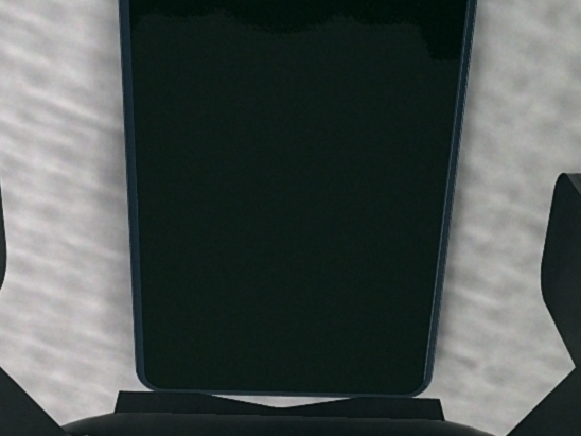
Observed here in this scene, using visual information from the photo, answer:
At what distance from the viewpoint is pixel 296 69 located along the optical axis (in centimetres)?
20.2

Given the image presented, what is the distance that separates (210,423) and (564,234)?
7.6cm

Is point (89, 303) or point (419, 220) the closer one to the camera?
point (419, 220)

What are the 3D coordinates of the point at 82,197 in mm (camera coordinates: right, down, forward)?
(-49, -5, 226)

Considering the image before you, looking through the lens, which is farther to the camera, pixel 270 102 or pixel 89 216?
pixel 89 216

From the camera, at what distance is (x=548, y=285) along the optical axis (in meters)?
0.15

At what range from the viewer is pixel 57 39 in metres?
0.21

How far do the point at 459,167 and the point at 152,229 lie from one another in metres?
0.07

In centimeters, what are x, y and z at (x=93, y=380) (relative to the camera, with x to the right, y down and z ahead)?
(-5.1, 4.2, 25.0)

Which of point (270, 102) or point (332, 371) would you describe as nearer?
point (270, 102)

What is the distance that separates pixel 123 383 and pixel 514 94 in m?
0.12

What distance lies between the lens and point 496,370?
0.25 m

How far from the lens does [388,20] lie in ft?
0.65

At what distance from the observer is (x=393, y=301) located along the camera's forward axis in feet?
0.75

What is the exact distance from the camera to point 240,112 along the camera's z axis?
206 mm

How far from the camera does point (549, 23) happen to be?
20.9 centimetres

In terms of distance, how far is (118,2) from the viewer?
0.21m

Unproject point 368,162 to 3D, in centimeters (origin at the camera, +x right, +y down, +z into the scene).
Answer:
(1.7, -1.2, 21.2)

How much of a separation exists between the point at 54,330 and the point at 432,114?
109 millimetres

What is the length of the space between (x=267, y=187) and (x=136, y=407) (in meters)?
0.13
